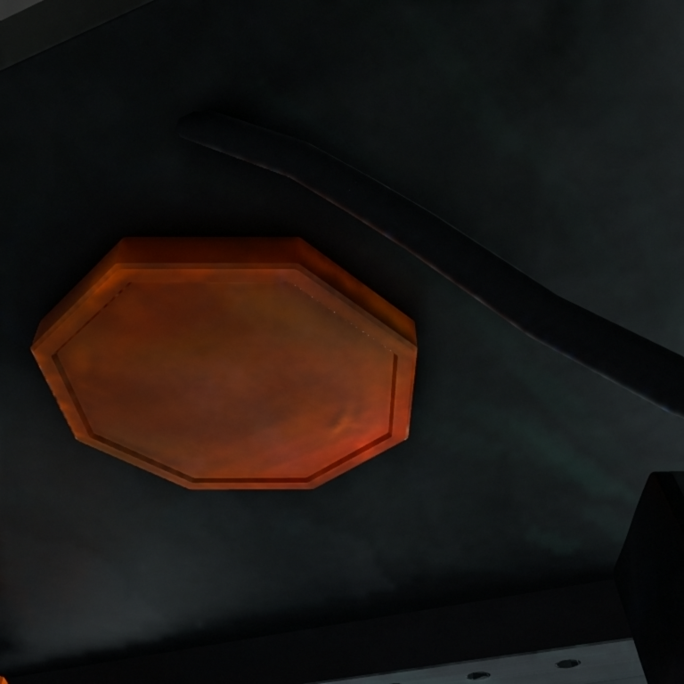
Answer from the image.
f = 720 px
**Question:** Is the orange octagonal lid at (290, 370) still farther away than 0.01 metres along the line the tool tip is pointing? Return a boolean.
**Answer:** True

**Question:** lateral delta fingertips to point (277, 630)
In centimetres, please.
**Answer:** It's 1.5 centimetres to the left.

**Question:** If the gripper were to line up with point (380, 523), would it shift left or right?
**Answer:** Should be right.

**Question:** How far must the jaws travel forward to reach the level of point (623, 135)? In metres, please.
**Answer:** It's 0.021 metres.

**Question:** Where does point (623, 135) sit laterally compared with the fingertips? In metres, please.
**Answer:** It comes to 0.043 metres to the right.

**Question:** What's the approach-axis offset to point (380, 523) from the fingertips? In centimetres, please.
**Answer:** It's 4.2 centimetres.

